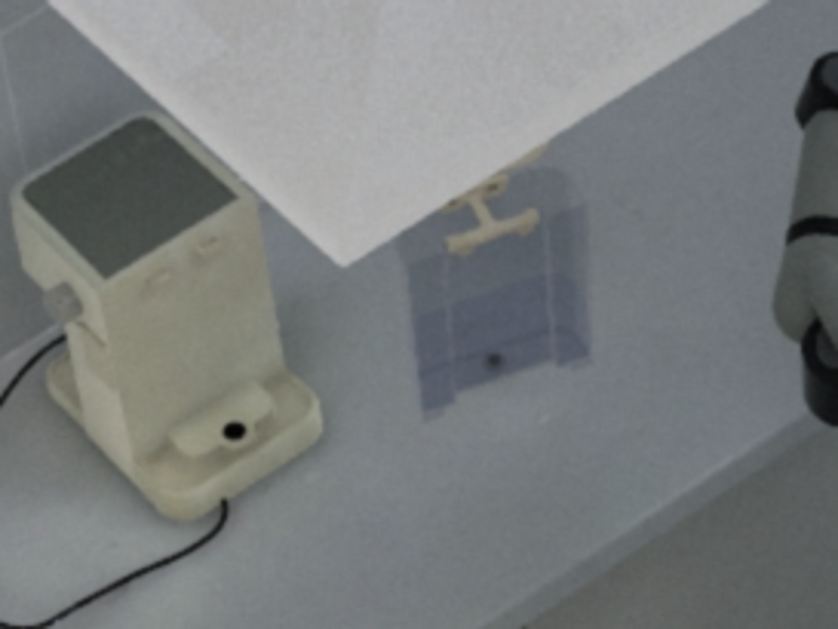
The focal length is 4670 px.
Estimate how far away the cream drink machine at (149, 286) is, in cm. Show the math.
Real span ≈ 37.8 cm
Opposite edges: (101, 129), (217, 505)
Span in pixels = sqrt((217 - 101)^2 + (505 - 129)^2) = 393 px
Distance from the camera = focal length * real span / span in pixels = 4670 * 37.8 / 393 = 449.2 cm
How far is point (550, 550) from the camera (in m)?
4.410
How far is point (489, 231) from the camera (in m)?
4.364
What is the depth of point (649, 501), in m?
4.432
